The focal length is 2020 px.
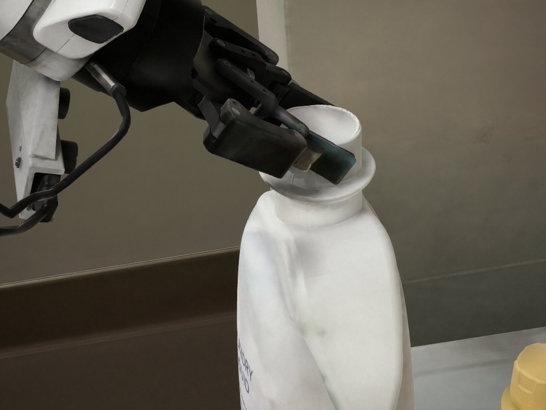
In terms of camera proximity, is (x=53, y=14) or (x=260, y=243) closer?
(x=53, y=14)

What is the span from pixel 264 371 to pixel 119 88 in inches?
10.03

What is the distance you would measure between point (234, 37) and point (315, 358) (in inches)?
8.03

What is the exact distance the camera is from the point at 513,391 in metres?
1.144

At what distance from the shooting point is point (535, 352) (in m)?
1.147

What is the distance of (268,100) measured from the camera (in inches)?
46.33

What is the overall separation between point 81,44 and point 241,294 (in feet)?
0.823

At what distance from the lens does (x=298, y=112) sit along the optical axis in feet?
4.071

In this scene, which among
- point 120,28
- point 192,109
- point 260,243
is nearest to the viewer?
point 120,28

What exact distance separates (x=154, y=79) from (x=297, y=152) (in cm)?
9.3

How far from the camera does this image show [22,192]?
3.738 feet

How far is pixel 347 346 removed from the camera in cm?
121.1

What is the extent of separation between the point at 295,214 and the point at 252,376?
0.407ft

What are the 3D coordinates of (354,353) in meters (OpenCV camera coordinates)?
(0.049, 0.089, 1.213)

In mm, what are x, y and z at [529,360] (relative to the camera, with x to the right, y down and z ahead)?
(145, 88, 1141)

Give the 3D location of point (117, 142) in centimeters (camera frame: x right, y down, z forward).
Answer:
(-8.3, -3.3, 107.5)

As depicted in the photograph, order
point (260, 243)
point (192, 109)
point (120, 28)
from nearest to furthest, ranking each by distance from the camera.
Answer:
point (120, 28) → point (192, 109) → point (260, 243)

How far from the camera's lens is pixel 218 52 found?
119.5cm

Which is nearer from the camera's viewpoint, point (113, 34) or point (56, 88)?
point (113, 34)

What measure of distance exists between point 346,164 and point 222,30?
116 mm

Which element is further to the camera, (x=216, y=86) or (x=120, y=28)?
(x=216, y=86)

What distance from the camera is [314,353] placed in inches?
47.63

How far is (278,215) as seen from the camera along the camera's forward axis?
4.089 ft
